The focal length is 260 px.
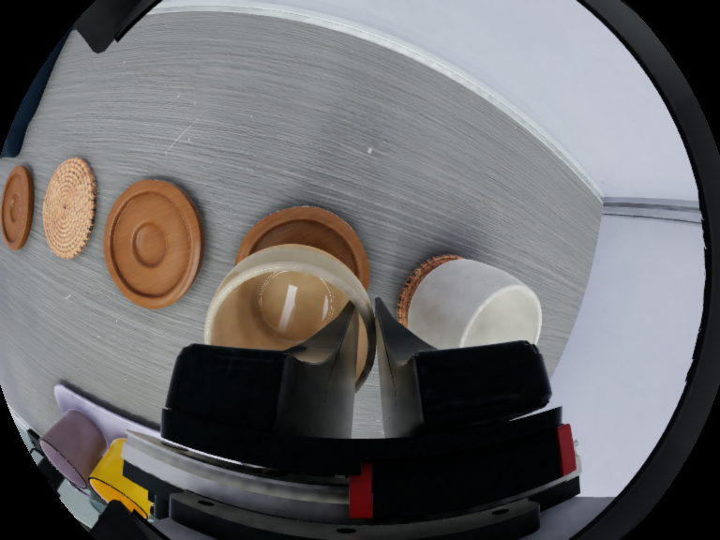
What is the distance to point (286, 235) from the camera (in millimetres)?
194

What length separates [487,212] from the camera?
23.7cm

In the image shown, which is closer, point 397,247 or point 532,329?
point 532,329

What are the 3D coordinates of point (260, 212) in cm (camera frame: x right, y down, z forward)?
(-7.9, -4.6, 19.4)

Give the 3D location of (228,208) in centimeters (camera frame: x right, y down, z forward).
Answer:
(-10.6, -4.9, 18.7)

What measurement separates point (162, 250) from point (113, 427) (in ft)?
0.885

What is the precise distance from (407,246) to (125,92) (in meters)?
0.326

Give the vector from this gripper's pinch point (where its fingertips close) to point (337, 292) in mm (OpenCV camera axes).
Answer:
(-19, 4, 53)

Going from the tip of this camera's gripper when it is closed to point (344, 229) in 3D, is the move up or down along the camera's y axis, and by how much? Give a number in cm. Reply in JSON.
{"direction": "up", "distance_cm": 4.4}

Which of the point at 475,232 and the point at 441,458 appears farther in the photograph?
the point at 475,232

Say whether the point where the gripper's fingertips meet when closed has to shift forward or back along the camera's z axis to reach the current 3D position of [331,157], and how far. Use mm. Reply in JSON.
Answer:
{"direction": "forward", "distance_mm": 55}

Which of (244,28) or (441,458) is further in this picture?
(244,28)

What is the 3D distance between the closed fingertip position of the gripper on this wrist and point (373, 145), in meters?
0.133

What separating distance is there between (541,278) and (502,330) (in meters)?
0.128

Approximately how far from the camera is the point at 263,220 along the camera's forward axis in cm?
18.4

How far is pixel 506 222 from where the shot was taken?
244 mm

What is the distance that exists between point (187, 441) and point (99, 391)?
35.3 centimetres

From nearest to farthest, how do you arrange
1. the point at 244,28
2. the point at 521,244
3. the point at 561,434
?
the point at 561,434 < the point at 244,28 < the point at 521,244

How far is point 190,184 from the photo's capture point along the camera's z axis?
176 millimetres

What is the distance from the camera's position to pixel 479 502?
2.0cm

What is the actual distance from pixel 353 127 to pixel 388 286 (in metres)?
0.141

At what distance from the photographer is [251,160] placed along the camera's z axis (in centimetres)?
18.4

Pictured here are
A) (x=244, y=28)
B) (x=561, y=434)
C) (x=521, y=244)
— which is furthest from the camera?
(x=521, y=244)

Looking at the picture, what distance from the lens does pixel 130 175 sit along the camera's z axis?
15.9 cm

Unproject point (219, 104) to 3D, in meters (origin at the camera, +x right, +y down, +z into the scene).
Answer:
(-0.119, -0.141, 0.168)

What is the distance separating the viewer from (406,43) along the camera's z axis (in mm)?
199

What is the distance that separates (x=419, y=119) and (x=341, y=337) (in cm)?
20.9
